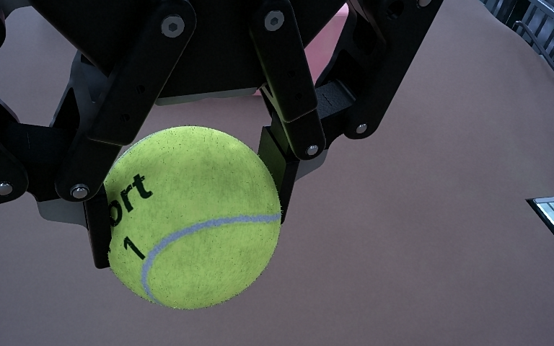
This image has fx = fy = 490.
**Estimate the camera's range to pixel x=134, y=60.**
11.4cm

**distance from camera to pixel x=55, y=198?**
14.4cm

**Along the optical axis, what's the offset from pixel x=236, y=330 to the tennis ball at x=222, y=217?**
-22.0cm

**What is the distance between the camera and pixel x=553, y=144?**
63.4cm

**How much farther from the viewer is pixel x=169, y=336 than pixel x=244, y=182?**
20.1cm

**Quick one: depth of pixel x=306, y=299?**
40.6cm

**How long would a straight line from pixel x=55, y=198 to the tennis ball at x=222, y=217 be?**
4.9cm

